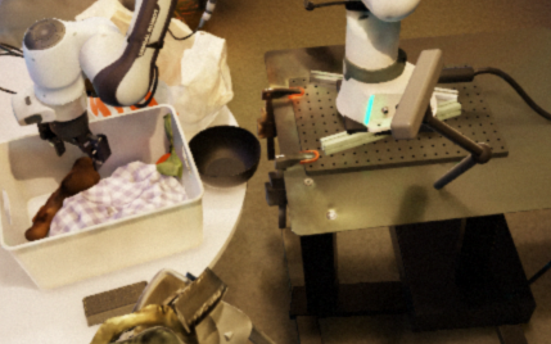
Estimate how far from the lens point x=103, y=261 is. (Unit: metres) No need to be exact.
1.4 meters
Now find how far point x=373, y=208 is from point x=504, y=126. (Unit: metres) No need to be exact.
0.4 meters
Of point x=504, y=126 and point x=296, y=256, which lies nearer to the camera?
Point x=504, y=126
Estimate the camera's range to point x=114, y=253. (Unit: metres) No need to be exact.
1.4 meters
